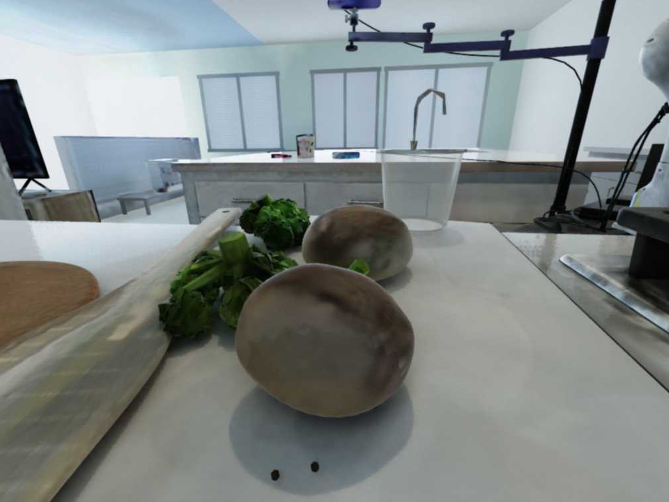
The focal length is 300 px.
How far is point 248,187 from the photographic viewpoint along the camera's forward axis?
131.7 cm

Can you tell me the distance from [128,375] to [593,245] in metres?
0.322

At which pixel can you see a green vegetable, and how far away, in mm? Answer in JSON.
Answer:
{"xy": [281, 224], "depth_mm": 210}

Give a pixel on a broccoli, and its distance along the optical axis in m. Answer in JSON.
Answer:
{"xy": [237, 272], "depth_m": 0.125}

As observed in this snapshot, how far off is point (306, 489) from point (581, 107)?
53.24 inches

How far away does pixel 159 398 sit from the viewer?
94 mm

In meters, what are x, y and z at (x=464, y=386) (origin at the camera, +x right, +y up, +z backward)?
(0.042, -0.043, -0.097)

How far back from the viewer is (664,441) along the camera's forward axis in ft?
0.260

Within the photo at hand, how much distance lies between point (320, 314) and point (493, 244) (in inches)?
7.71

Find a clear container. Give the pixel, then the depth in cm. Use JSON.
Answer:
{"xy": [413, 199], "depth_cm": 23.7}

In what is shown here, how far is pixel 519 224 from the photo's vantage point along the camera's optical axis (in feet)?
4.035

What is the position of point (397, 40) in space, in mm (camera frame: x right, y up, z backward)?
(215, 717, -1026)

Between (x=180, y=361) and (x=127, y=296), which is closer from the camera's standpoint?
(x=180, y=361)

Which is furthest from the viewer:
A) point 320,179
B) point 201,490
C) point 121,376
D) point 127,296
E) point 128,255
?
point 320,179

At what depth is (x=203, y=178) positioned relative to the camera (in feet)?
4.431

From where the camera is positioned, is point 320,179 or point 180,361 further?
point 320,179

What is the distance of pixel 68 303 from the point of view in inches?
6.04

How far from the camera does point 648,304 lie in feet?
0.499

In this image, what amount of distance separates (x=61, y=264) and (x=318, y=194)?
111.8 cm

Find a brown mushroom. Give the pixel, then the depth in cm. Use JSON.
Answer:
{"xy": [353, 368], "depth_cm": 7.1}

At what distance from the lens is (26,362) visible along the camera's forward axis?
10.0 cm
